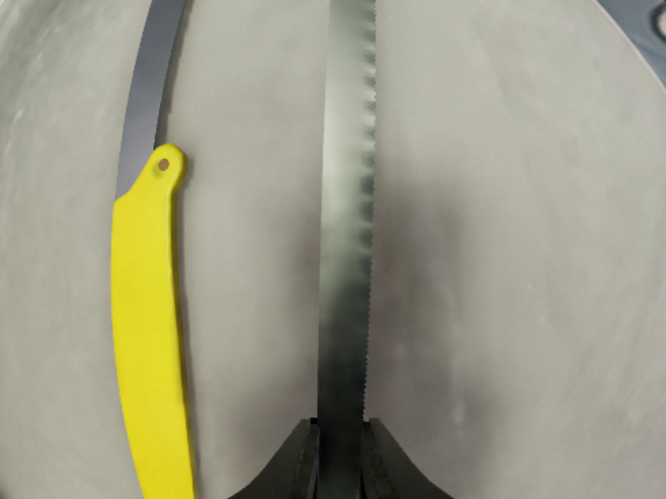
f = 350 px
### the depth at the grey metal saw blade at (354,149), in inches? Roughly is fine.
3 inches

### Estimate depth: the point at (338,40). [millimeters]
73 millimeters

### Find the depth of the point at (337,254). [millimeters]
77 millimeters

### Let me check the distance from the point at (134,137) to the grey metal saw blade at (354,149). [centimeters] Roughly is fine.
8 centimeters

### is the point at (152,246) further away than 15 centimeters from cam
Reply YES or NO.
NO

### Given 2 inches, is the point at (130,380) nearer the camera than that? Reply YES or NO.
NO

